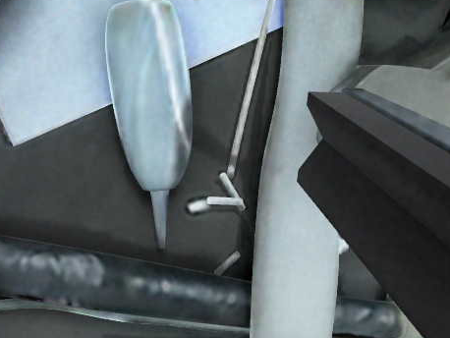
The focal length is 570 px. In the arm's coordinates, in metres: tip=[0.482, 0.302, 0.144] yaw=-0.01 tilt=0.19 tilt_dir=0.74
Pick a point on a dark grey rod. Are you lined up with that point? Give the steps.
Dark grey rod: pixel (126, 287)
Where the gripper would land: (89, 92)
Gap right in the image ≈ 0.012 m
Gap up in the image ≈ -0.068 m
Image right, in the arm's axes = (cos(yaw), sin(yaw)) = (cos(-0.01), sin(-0.01)) = (1.000, -0.010)
Image up, in the arm's axes = (-sin(yaw), cos(yaw)) = (0.010, 1.000)
Move = gap right × image right + gap up × image up = 0.012 × (1.000, -0.010) + (-0.068) × (0.010, 1.000) = (0.011, -0.068) m
New position = tip + move = (0.482, 0.302) + (0.011, -0.068) = (0.493, 0.234) m
Length of the move = √(0.011² + (-0.068)²) = 0.069 m
Lined up (within 0.02 m)? 0.069 ≥ 0.02, so no
